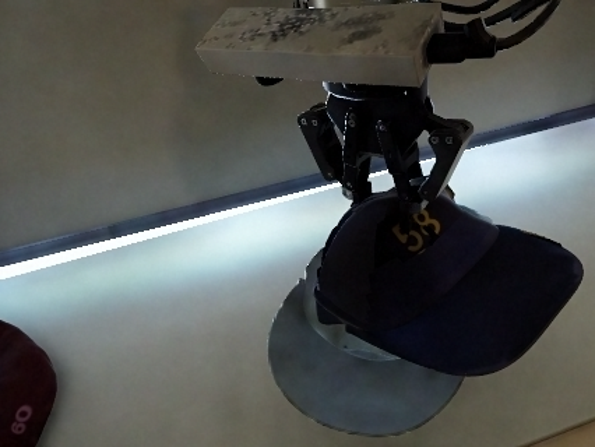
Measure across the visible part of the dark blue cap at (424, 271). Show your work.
True span ≈ 17.6 cm
Edges: (331, 230), (548, 326)
Span in pixels = √((548 - 331)² + (326 - 230)²) = 237 px
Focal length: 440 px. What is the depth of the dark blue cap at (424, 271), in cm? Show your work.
Distance = focal length × true span / span in pixels = 440 × 17.6 / 237 = 32.7 cm
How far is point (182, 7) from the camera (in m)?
0.443
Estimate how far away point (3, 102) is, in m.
0.450
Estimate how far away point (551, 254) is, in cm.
37.1
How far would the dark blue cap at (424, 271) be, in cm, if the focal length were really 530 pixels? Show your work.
Distance = focal length × true span / span in pixels = 530 × 17.6 / 237 = 39.4 cm
